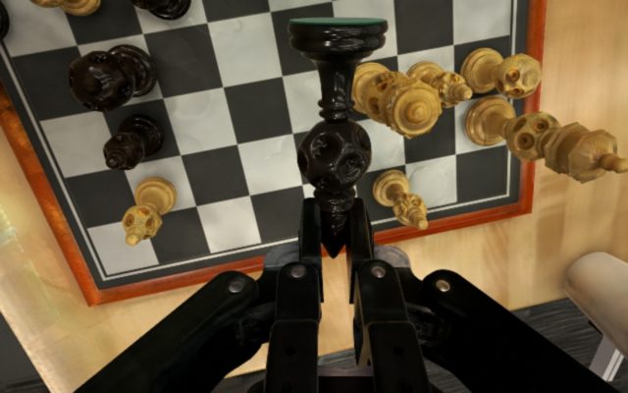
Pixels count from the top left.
> Tell me how far into the scene the light wooden chess pawn at pixel (387, 189) sits, measured from the camera. In mm, please. Tell me briefly.
296 millimetres.
> Measure the straight-line distance from the light wooden chess pawn at pixel (387, 189) to the point at (43, 218). In mm, please. Tell me briefly.
260 millimetres or so.
> what depth is the point at (50, 386) at
In mm, please. Tell me briefly.
Close to 365 millimetres.
